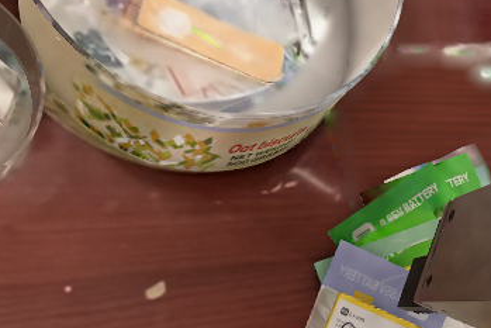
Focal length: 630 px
camera-to-round biscuit tub at x=69, y=73 distance:
31.5 centimeters.
camera-to-orange rectangular packet at x=246, y=42 distance:
37.7 centimeters.
the orange rectangular packet at x=246, y=42 max extent:
8.8 centimeters.
